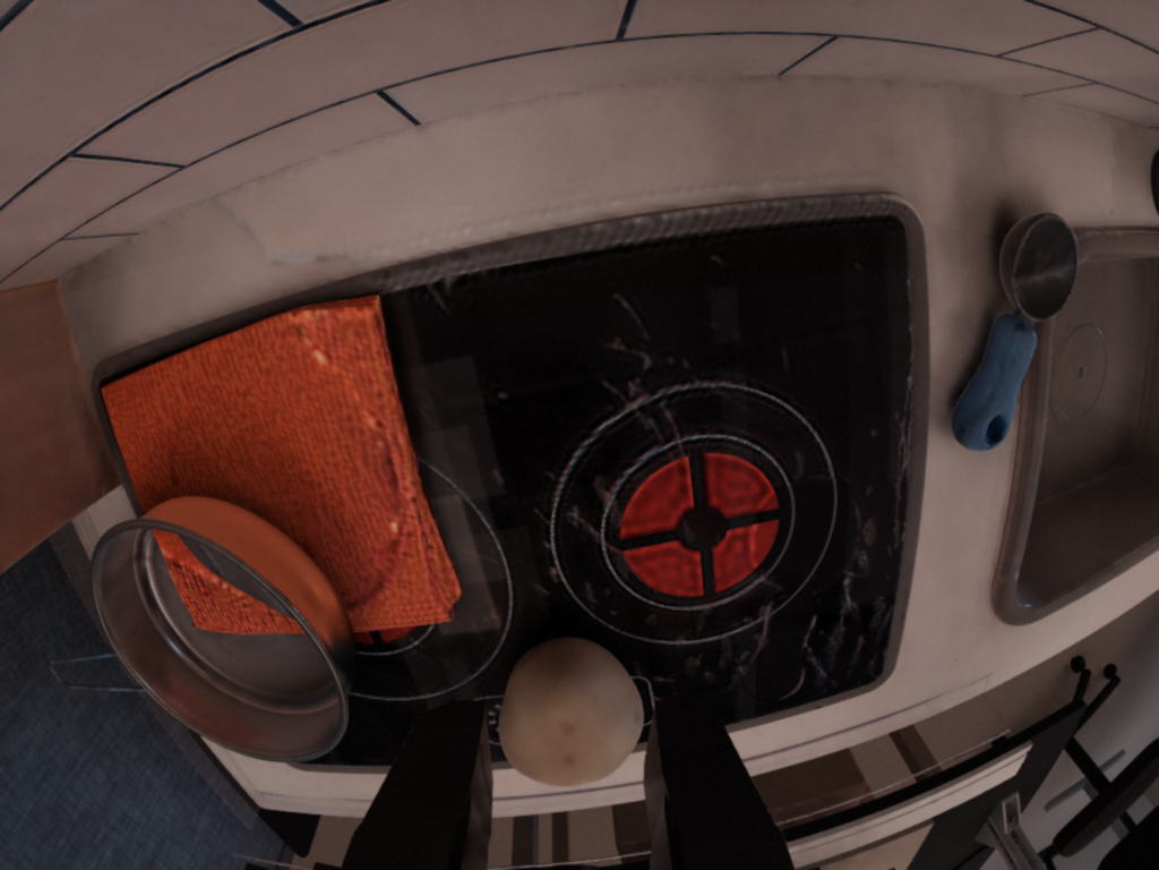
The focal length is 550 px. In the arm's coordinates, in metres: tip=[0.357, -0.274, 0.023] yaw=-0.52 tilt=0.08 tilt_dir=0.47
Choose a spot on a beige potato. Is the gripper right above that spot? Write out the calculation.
Beige potato: pixel (554, 697)
Where the gripper would land: (562, 537)
Gap right in the picture ≈ -0.004 m
Gap up in the picture ≈ -0.036 m
Picture right, in the arm's axes = (cos(yaw), sin(yaw)) = (cos(-0.52), sin(-0.52)) = (0.868, -0.497)
Picture up, in the arm's axes = (-sin(yaw), cos(yaw)) = (0.497, 0.868)
Move = gap right * picture right + gap up * picture up = -0.004 * (0.868, -0.497) + (-0.036) * (0.497, 0.868) = (-0.021, -0.029) m
Target = tip + move = (0.357, -0.274) + (-0.021, -0.029) = (0.336, -0.303) m
Distance to move = sqrt((-0.021)^2 + (-0.029)^2) = 0.036 m
Lined up (within 0.02 m)? 0.036 >= 0.02, so no
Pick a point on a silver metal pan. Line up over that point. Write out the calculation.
Silver metal pan: pixel (183, 675)
Where the gripper would land: (562, 537)
Gap right in the picture ≈ -0.148 m
Gap up in the picture ≈ -0.057 m
Picture right, in the arm's axes = (cos(yaw), sin(yaw)) = (cos(-0.52), sin(-0.52)) = (0.868, -0.497)
Picture up, in the arm's axes = (-sin(yaw), cos(yaw)) = (0.497, 0.868)
Move = gap right * picture right + gap up * picture up = -0.148 * (0.868, -0.497) + (-0.057) * (0.497, 0.868) = (-0.157, 0.024) m
Target = tip + move = (0.357, -0.274) + (-0.157, 0.024) = (0.200, -0.250) m
Distance to move = sqrt((-0.157)^2 + 0.024^2) = 0.159 m
Lined up before the move (within 0.02 m)? 0.159 >= 0.02, so no
